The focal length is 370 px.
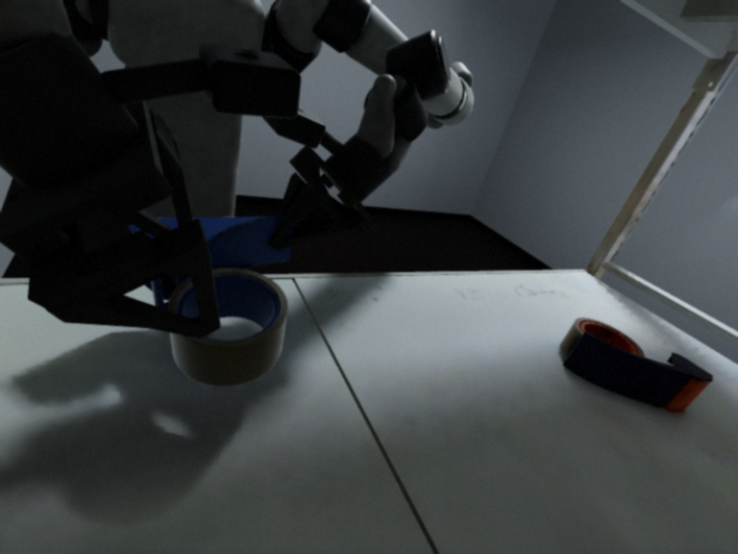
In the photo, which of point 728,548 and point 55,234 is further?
point 728,548

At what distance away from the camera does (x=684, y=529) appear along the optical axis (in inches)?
12.81

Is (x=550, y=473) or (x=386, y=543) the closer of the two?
(x=386, y=543)

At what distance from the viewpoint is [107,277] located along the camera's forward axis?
5.96 inches

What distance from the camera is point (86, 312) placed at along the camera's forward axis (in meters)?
0.16

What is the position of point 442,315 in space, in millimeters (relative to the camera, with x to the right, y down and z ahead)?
(105, 56, 533)

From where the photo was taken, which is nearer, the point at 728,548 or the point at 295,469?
the point at 295,469

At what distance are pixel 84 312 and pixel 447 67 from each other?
409mm

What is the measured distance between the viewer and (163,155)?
0.19 metres

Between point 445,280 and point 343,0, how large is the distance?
1.455 feet

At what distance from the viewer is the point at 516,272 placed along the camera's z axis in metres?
0.75

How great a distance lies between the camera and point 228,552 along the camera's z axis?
0.23m

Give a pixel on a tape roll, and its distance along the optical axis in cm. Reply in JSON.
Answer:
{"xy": [257, 350], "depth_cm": 27.5}

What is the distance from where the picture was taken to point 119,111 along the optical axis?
0.17 metres

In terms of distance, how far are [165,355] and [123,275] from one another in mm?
224

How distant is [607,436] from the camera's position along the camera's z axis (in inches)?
15.88

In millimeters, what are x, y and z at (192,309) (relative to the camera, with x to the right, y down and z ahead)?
(-145, 26, 306)

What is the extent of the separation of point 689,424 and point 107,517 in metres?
0.60
